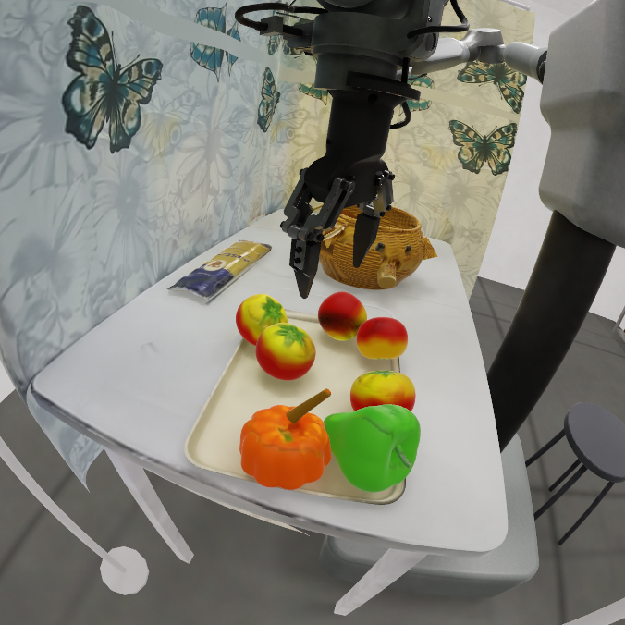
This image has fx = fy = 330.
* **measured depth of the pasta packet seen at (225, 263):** 64 centimeters
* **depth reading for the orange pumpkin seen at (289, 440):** 26 centimeters
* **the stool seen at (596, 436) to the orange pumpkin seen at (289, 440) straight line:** 99 centimeters
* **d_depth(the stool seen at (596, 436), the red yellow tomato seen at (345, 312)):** 23 centimeters
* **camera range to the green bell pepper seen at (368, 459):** 25 centimeters
